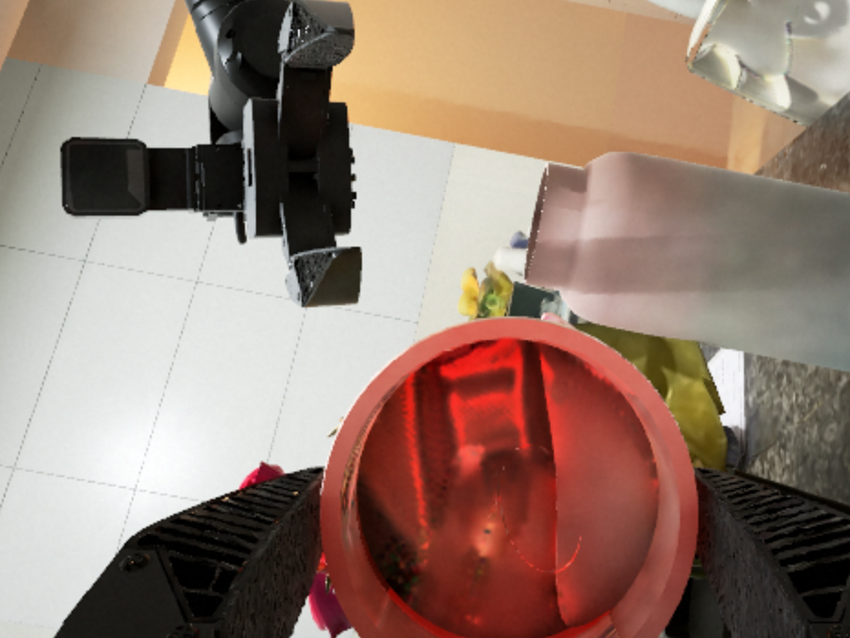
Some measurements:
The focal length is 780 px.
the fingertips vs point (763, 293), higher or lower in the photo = Lower.
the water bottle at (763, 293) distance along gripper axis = 21 centimeters.
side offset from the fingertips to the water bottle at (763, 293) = Right: 13 centimeters.
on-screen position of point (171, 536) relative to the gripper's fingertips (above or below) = Below.
